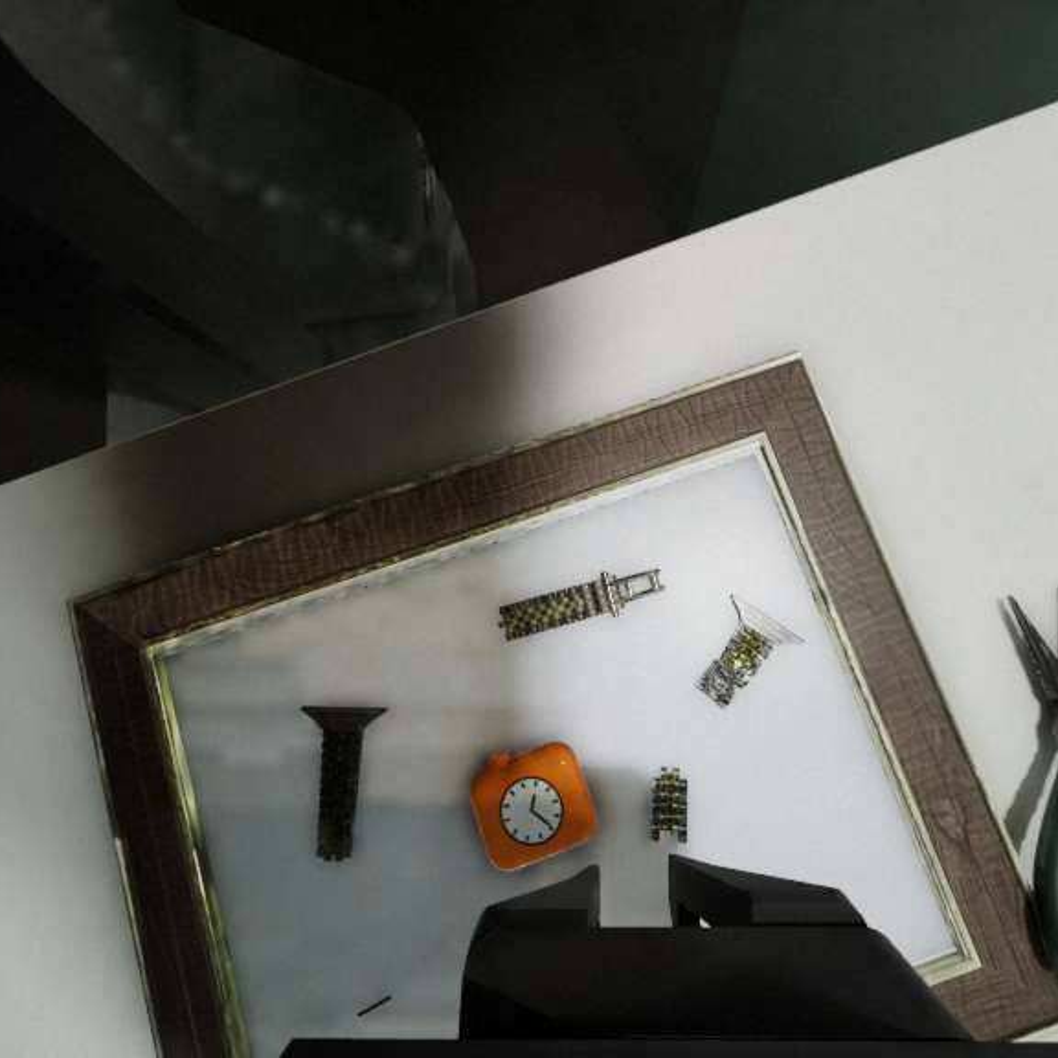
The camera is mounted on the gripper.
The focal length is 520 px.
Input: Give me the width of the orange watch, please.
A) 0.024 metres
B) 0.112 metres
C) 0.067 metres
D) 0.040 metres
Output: D) 0.040 metres
